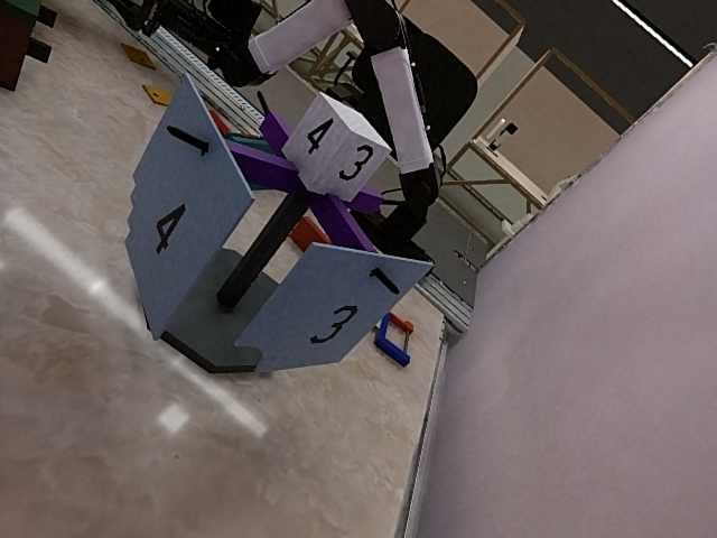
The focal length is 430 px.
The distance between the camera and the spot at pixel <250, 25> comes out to 72.8 cm.
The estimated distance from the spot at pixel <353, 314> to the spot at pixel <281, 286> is 10.0 cm.
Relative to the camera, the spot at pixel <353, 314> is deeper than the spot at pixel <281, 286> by 8.4 cm.
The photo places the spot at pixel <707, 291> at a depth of 37.3 cm.
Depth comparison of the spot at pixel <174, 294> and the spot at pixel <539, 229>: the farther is the spot at pixel <539, 229>.
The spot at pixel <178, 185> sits 31.1 cm from the camera.
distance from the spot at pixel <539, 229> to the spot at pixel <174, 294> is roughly 79.4 cm
